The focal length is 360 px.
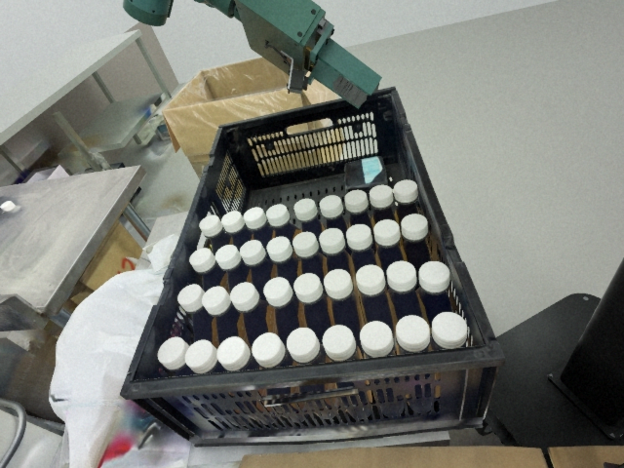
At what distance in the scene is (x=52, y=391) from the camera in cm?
54.5

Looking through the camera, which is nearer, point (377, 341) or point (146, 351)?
point (377, 341)

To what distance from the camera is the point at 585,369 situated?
2.680 ft

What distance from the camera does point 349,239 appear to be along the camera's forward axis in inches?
20.76

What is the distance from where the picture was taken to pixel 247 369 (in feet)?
1.495

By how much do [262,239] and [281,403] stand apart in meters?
0.293

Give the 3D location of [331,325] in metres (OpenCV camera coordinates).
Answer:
(0.029, 0.130, 0.518)

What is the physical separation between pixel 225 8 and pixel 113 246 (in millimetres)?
1105

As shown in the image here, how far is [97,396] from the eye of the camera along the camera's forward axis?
1.771 ft

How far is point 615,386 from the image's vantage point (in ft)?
2.480

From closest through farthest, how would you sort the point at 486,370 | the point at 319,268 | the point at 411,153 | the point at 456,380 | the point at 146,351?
the point at 486,370
the point at 456,380
the point at 146,351
the point at 319,268
the point at 411,153

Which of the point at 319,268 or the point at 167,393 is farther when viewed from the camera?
the point at 319,268

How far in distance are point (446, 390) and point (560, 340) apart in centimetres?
79.6

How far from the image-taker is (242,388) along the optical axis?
0.393 meters

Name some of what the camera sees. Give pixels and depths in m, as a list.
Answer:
- black crate [462,384]: 0.397 m

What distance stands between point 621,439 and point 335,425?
77.6 cm

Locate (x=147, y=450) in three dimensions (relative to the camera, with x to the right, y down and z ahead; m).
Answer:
(-0.243, 0.320, 0.536)

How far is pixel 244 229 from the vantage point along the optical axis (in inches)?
25.42
